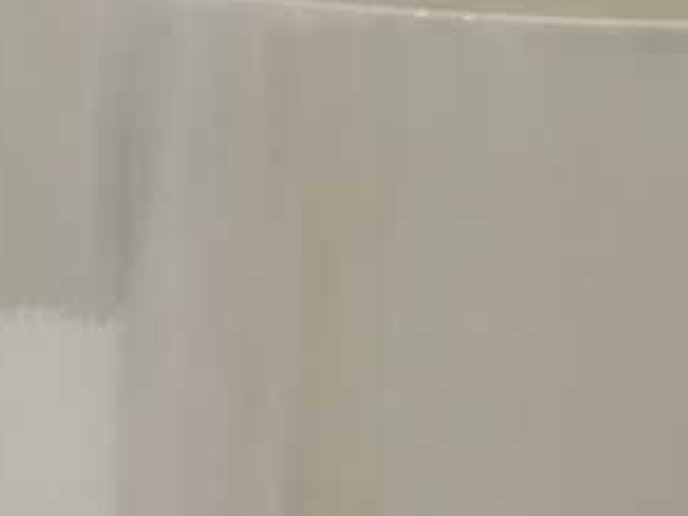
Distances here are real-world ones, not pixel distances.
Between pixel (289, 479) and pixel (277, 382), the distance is 0.7 cm.
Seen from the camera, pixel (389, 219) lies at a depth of 30.3 cm.
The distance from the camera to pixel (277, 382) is 30.9 cm.
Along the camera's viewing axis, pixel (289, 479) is 31.0 cm out.
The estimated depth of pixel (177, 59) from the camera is 31.2 cm.
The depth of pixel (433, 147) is 30.2 cm.
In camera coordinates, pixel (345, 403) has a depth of 30.7 cm.
